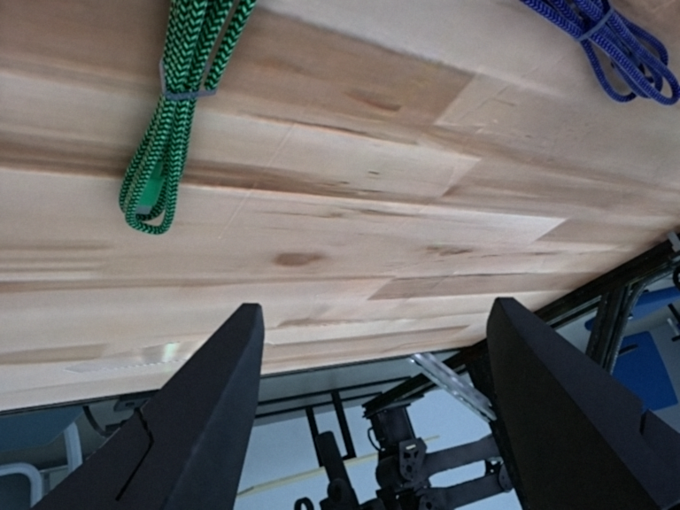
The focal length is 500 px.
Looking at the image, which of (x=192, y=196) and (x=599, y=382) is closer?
(x=599, y=382)

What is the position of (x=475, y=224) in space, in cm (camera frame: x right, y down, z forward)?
(9.1, -2.1, 33.4)

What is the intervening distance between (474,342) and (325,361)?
24.8 centimetres

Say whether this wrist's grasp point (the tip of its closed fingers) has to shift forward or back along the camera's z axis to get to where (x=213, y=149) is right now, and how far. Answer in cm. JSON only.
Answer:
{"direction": "forward", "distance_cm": 9.2}

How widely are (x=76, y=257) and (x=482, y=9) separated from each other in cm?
20.5

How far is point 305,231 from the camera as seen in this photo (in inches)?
10.89

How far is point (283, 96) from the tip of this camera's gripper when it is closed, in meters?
0.107

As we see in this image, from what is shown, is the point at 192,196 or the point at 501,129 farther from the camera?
the point at 501,129

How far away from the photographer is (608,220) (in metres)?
0.403

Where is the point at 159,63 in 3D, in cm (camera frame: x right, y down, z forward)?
(-5.6, -6.0, 15.5)

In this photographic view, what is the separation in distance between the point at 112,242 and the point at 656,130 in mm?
302

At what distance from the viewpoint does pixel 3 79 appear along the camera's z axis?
0.475ft

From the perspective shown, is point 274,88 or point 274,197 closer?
point 274,88

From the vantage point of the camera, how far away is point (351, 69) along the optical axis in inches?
7.07

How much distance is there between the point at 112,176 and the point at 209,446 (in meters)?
0.153

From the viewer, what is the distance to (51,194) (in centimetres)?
19.3

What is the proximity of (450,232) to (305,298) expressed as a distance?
116mm

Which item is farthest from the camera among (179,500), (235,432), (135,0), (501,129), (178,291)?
(178,291)

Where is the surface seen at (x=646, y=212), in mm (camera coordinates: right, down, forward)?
(254, -35, 412)

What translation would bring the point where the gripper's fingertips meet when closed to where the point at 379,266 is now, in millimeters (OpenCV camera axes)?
(21, -3, 248)

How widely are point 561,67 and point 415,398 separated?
74.5cm

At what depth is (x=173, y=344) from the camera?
376 millimetres

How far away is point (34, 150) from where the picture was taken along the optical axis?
17.2 centimetres

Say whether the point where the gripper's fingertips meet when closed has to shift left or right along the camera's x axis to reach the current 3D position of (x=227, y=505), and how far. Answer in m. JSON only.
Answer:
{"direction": "left", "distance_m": 0.026}

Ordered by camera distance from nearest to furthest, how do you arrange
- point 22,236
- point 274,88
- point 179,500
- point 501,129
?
point 179,500
point 274,88
point 22,236
point 501,129

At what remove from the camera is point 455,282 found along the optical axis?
0.434 m

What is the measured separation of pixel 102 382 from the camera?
40.8cm
